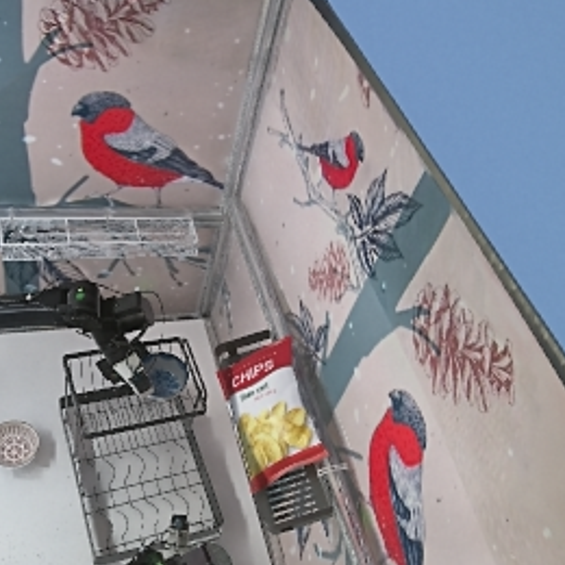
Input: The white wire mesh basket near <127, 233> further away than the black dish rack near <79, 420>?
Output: Yes
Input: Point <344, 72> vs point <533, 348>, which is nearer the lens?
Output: point <533, 348>
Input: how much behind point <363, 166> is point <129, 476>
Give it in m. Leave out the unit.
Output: 0.38
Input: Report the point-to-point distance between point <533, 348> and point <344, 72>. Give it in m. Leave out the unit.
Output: 0.60
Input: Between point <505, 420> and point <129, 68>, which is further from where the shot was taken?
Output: point <129, 68>
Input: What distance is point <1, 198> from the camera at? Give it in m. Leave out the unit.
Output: 1.46
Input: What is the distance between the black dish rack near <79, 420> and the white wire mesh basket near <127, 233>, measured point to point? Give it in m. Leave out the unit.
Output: 0.50
